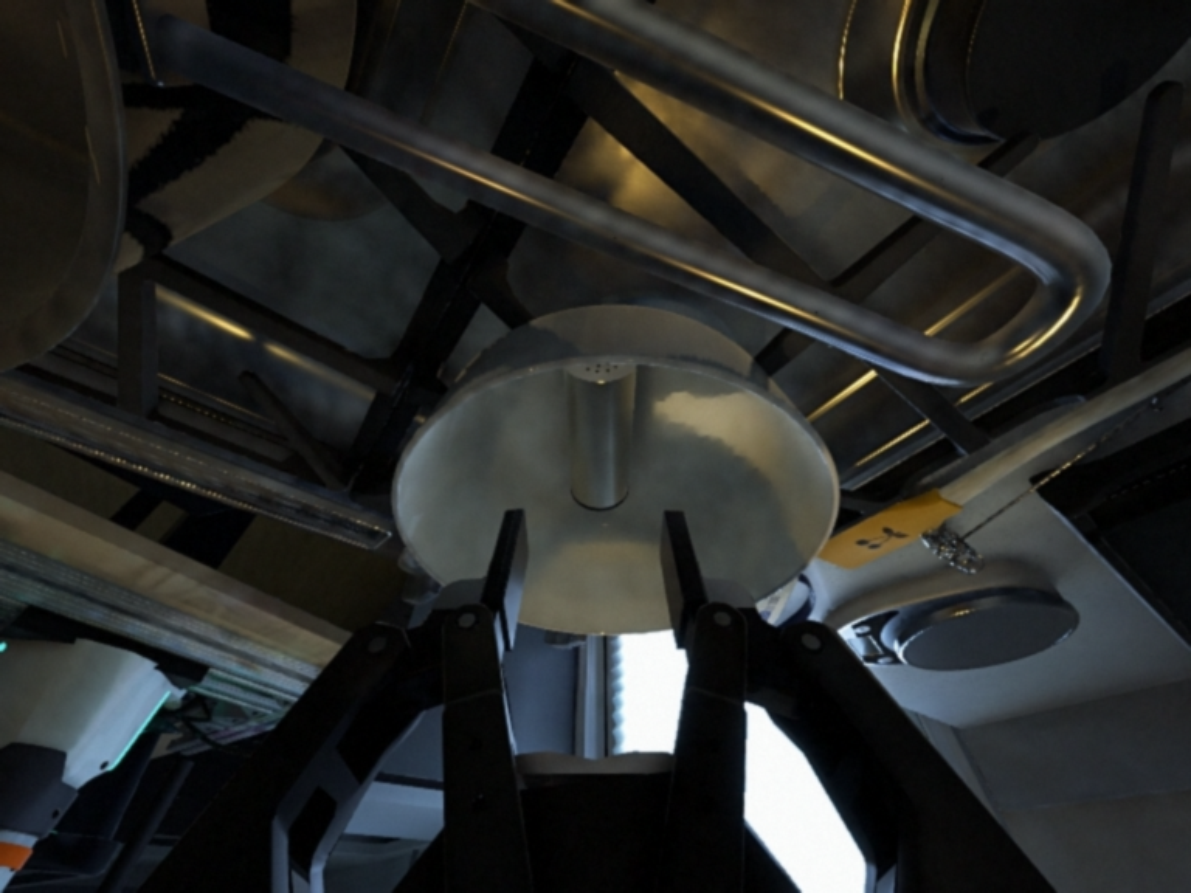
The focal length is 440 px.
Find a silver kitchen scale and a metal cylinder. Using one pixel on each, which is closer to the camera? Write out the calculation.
Silver kitchen scale: at (1004, 630), depth ≈ 39.1 cm
Metal cylinder: at (599, 388), depth ≈ 17.2 cm
Depths: 17.2 < 39.1
Answer: metal cylinder
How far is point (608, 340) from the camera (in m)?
0.134
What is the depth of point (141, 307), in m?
0.188
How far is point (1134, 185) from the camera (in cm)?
15.7
